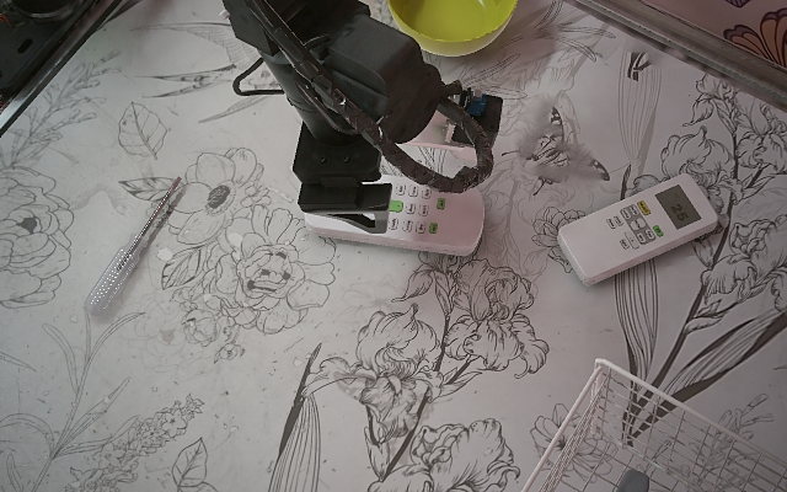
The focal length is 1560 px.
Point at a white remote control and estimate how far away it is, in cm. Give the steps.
Location: (625, 223)
Opposite edges: (568, 259), (705, 197)
Size in the image = √((705 − 568)² + (259 − 197)²) = 150 px
True size ≈ 12.6 cm
Depth = focal length × true size ÷ size in the image = 1560 × 12.6 ÷ 150 = 131.0 cm
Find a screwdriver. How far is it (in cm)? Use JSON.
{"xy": [100, 292], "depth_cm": 121.3}
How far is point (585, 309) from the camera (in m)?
1.23
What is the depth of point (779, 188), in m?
1.28
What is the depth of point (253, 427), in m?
1.18
